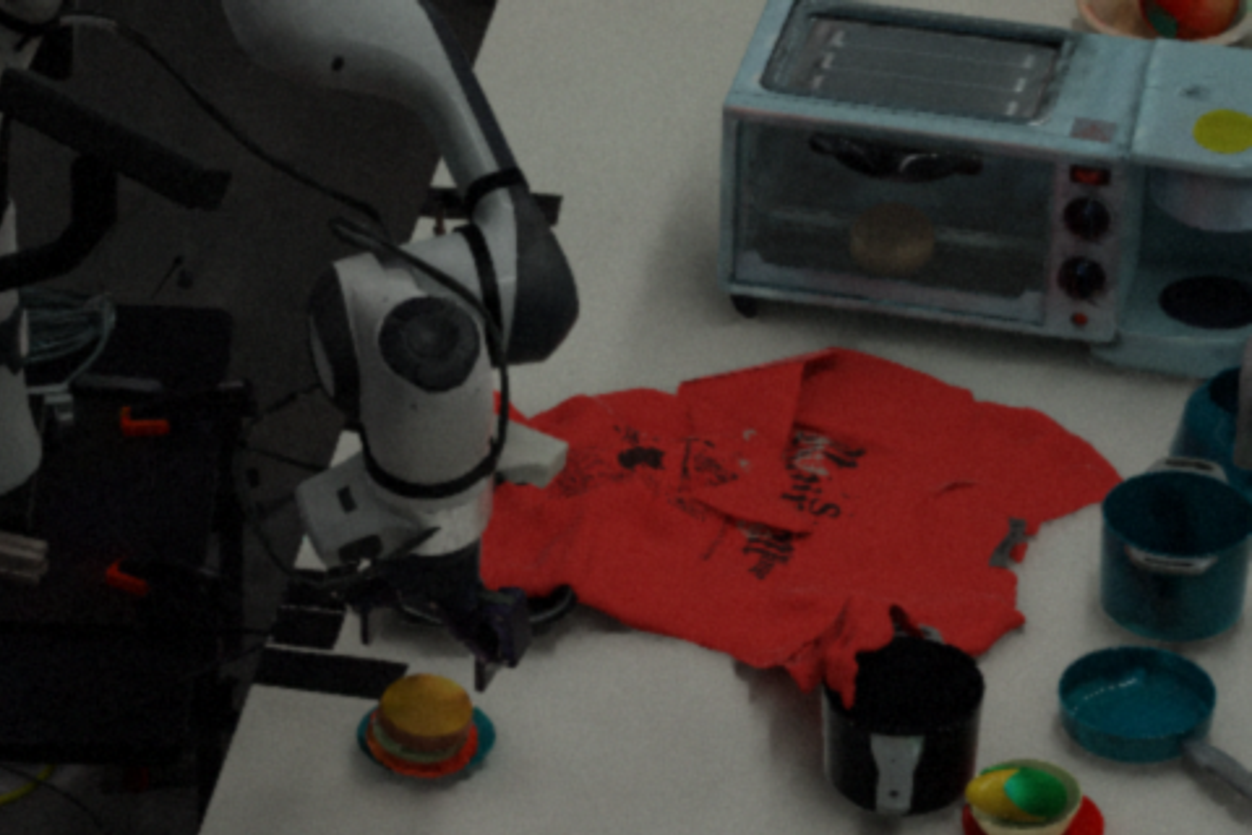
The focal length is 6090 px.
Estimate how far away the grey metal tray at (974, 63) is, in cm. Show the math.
Real size ≈ 22.7 cm
Opposite edges: (777, 41), (1063, 78)
Apparent size = √((1063 − 777)² + (78 − 41)²) = 288 px
Distance from the camera = focal length × real size ÷ apparent size = 6090 × 22.7 ÷ 288 = 480.0 cm
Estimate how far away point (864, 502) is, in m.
4.625
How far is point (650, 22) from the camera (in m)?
5.245
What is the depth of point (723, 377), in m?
4.734
